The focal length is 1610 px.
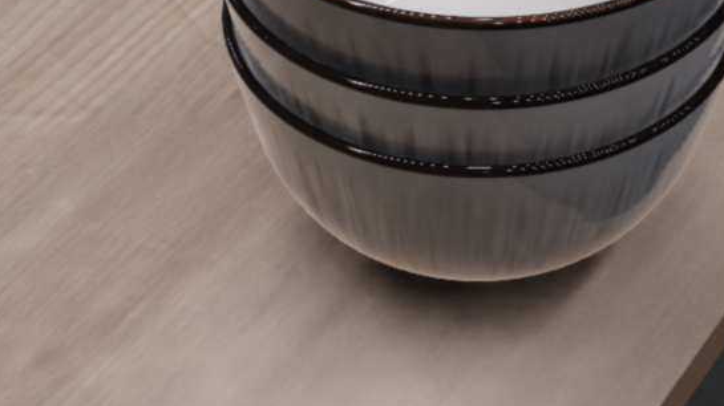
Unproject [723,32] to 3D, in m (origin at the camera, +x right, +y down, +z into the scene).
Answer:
(0.074, -0.035, 0.329)

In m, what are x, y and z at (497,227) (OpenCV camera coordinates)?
(0.028, 0.005, 0.336)

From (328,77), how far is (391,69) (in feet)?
0.04

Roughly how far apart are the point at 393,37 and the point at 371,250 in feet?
0.23

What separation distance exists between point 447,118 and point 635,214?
0.06 metres

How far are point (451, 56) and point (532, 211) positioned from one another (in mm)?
46

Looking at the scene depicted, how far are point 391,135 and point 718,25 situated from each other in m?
0.07

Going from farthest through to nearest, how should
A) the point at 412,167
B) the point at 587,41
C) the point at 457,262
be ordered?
the point at 457,262, the point at 412,167, the point at 587,41

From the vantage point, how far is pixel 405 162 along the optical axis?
323 mm

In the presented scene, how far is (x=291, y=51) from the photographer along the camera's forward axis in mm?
321

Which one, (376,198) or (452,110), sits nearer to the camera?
(452,110)

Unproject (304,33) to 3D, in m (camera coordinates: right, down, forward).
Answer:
(-0.011, -0.033, 0.317)

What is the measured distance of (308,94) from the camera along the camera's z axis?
0.33 metres

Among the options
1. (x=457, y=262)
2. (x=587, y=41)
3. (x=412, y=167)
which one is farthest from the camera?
(x=457, y=262)

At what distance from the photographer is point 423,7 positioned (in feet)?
1.26

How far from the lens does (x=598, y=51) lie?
30.5cm

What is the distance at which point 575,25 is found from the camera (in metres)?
0.30

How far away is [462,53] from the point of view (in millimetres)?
301

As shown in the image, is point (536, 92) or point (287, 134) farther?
point (287, 134)

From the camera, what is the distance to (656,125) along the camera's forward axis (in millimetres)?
328

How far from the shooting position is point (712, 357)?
1.275ft
